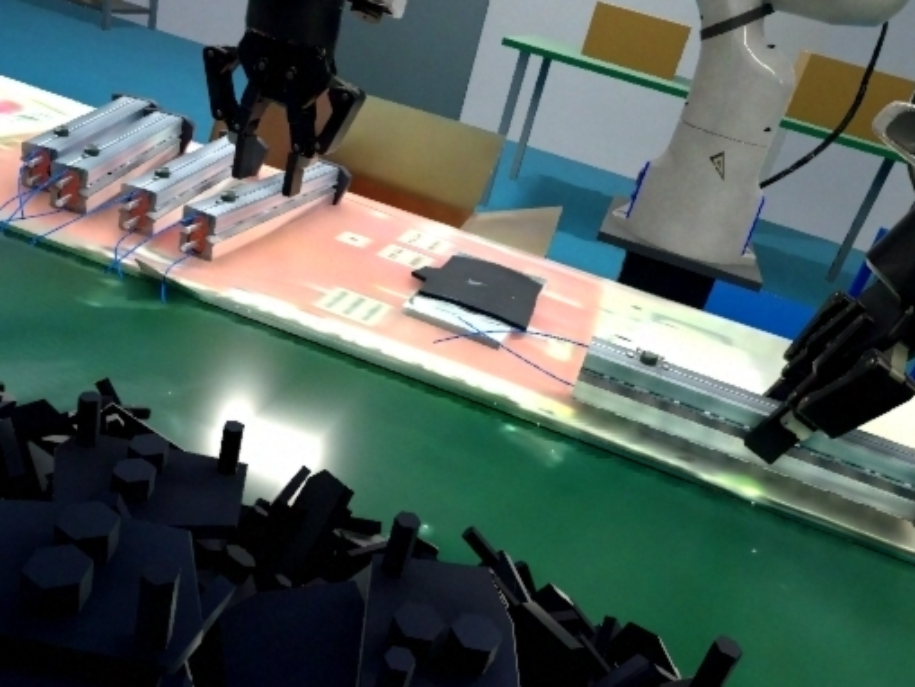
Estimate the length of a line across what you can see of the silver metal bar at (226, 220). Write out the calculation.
Actual span ≈ 4.5 cm
Edge pixels: (217, 194), (237, 248)
Span in pixels = sqrt((237 - 217)^2 + (248 - 194)^2) = 58 px
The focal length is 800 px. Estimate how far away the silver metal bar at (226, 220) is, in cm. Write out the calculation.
Distance from the camera = focal length * actual span / span in pixels = 800 * 4.5 / 58 = 62.1 cm
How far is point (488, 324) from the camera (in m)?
0.621
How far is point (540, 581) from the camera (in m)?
0.393
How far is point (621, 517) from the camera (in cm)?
45.9
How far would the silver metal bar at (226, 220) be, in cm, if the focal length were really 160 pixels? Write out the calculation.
Distance from the camera = focal length * actual span / span in pixels = 160 * 4.5 / 58 = 12.4 cm
